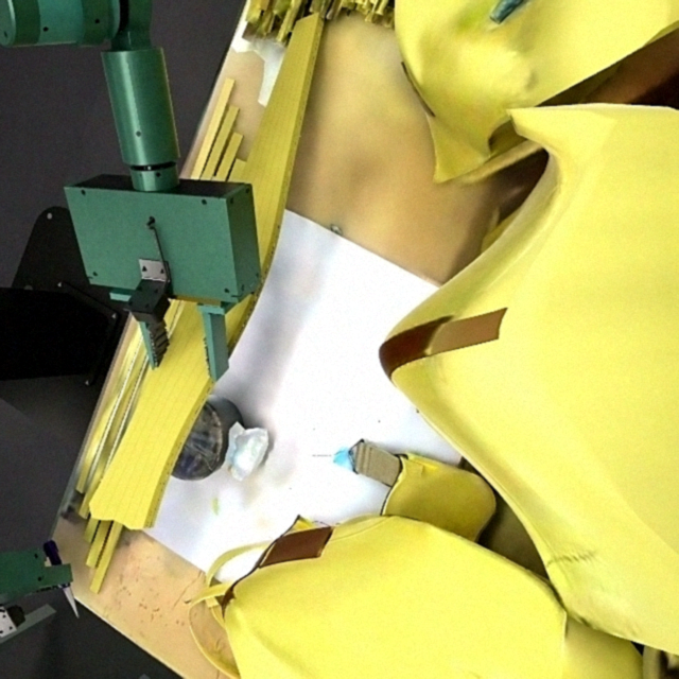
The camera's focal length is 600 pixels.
[request] How far from the yellow strap @ (115, 432) is the spot at pixel (54, 40), in cm? Answer in a sentence.
[reply] Between the spot at pixel (54, 40) and the yellow strap @ (115, 432), the distance is 55.6 cm.
[request] How far from the spot at pixel (469, 176) is the spot at pixel (313, 490), in cm? Answer in a sentence.
[reply] Between the spot at pixel (313, 490) and the spot at pixel (469, 176), the distance is 41.7 cm.
[request] How far from the spot at pixel (466, 336) is the spot at pixel (143, 440), in cm? Answer in a sentence.
[reply] Between the spot at pixel (143, 440) and the spot at pixel (466, 336), the distance is 29.7 cm.
